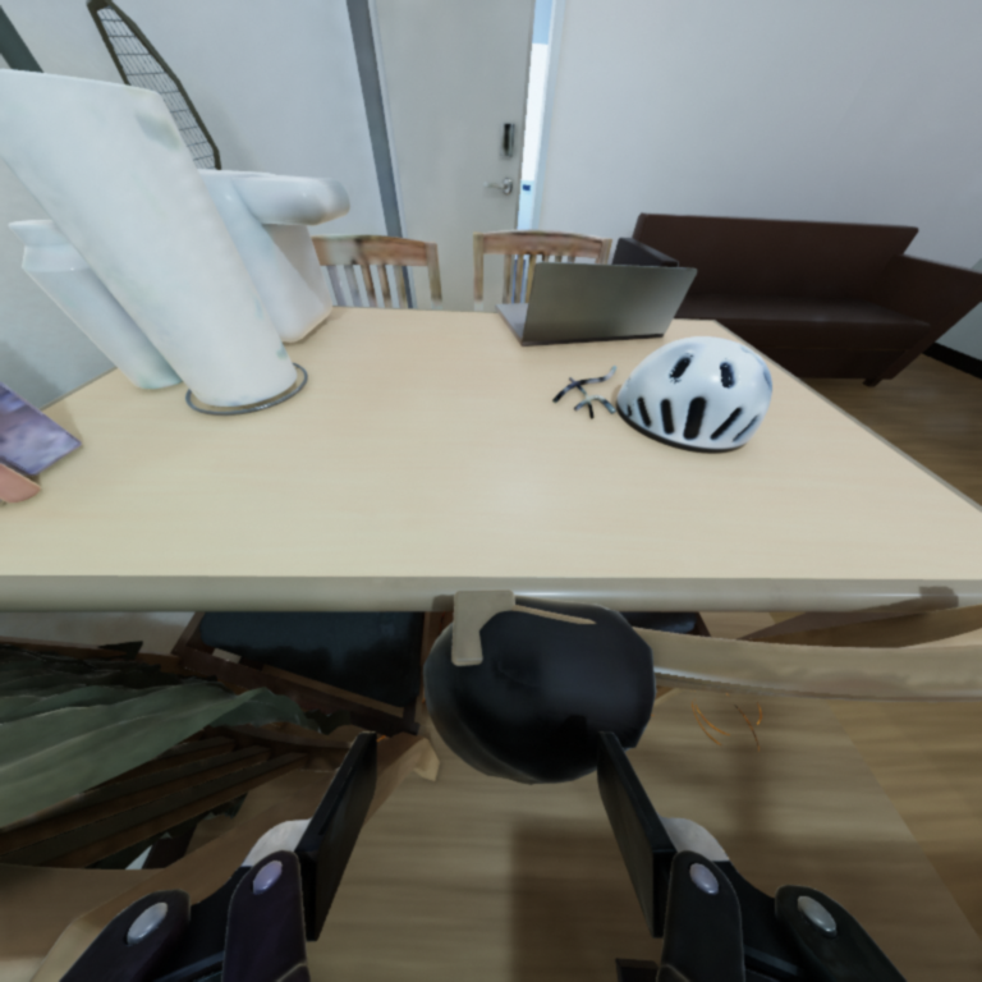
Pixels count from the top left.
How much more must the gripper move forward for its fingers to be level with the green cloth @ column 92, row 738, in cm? 4cm more.
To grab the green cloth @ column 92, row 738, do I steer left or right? Should be left.
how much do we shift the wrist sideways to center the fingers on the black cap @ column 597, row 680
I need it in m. Should be 0.05m right.
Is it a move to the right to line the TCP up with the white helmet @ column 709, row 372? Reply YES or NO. YES
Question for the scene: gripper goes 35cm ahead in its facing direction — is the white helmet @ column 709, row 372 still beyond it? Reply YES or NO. NO
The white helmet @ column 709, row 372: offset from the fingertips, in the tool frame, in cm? Move the gripper 27cm right, 25cm up and 23cm forward.
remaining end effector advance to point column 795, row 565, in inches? About 7in.
